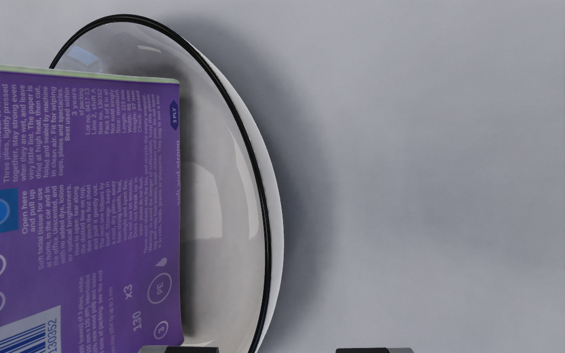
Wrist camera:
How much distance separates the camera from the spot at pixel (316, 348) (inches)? 6.9 inches.
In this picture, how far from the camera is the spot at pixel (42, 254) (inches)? 5.5 inches.
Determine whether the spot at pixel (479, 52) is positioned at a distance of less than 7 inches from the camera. Yes.
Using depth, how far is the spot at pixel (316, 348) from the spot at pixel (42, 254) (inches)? 4.3 inches.
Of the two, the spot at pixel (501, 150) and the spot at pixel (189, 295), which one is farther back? The spot at pixel (189, 295).
